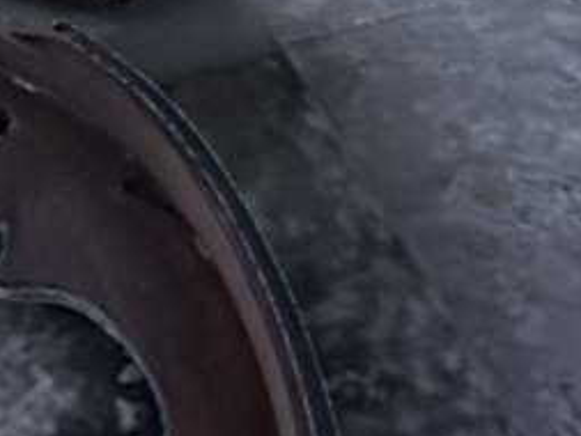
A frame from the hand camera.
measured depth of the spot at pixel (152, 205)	3.8 inches
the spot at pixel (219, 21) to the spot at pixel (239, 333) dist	4.0 inches
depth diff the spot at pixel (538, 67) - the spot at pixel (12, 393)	2.4 inches
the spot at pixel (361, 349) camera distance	4.3 inches
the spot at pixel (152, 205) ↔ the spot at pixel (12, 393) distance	1.8 inches
